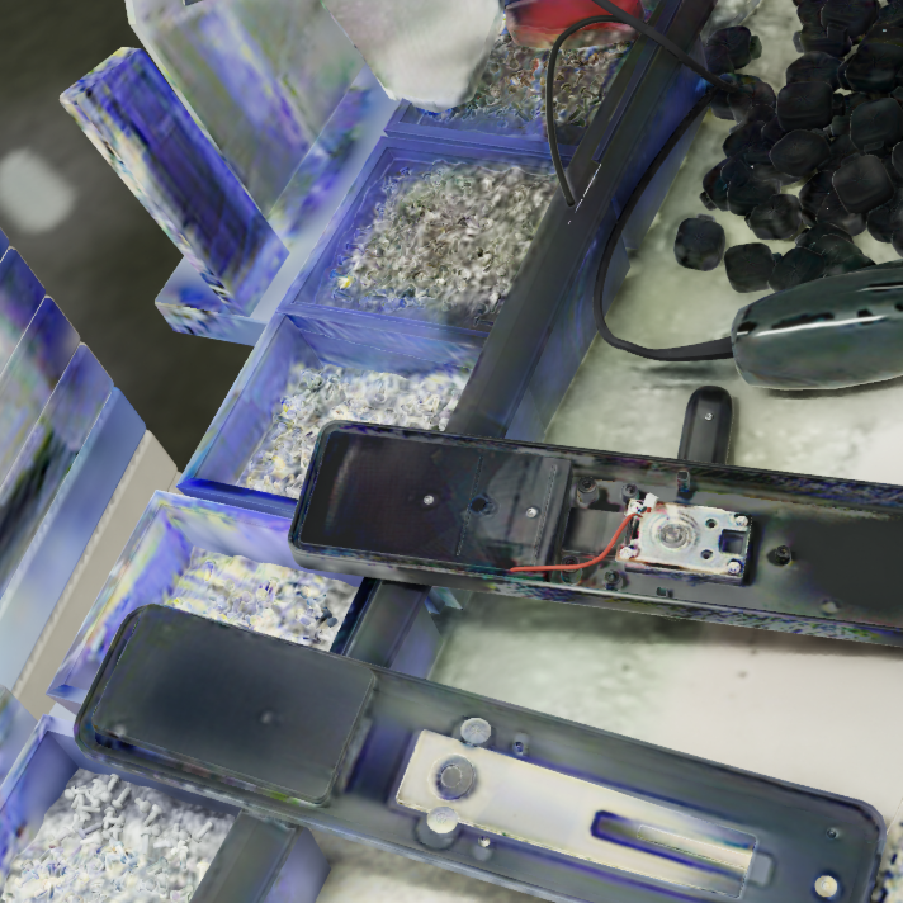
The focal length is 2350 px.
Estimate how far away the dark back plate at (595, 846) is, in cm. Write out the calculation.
True size ≈ 34.2 cm
Opposite edges: (94, 679), (871, 896)
Apparent size = √((871 − 94)² + (896 − 679)²) = 807 px
Depth = focal length × true size / apparent size = 2350 × 34.2 / 807 = 99.6 cm
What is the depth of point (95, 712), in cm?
101.3
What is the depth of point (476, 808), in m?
0.989
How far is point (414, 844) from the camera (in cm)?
98.4
